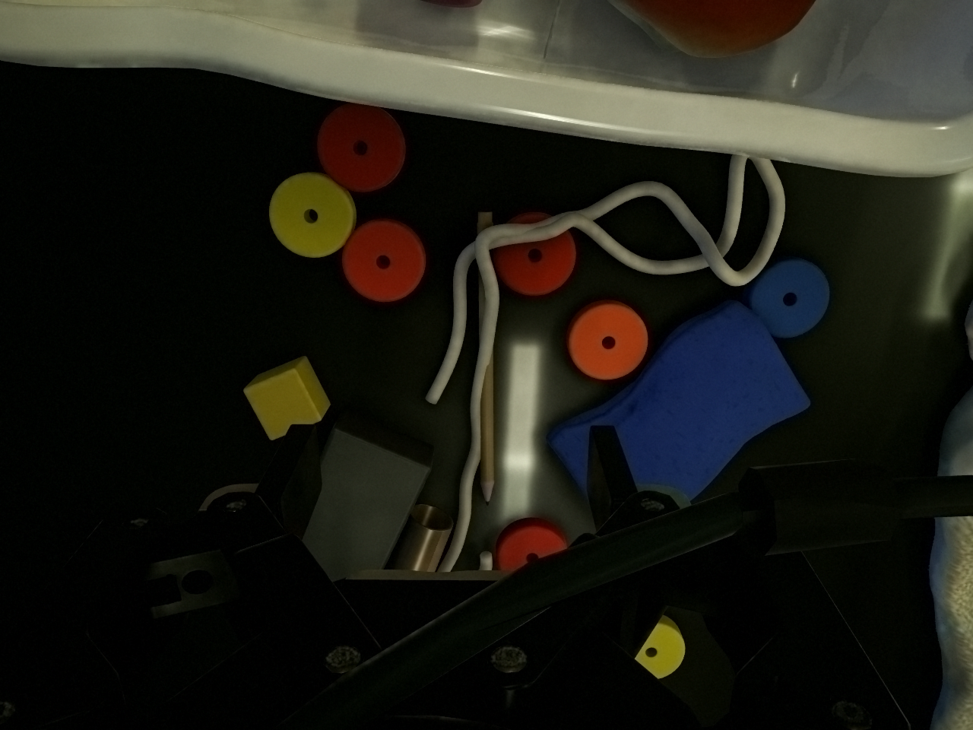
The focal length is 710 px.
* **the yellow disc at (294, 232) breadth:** 3.7 cm
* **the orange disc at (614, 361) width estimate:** 3.7 cm
